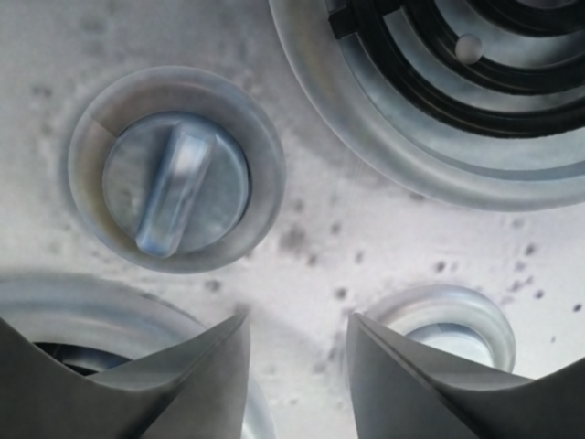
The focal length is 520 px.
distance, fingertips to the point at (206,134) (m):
0.051
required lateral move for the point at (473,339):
right
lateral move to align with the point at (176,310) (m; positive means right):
-0.035
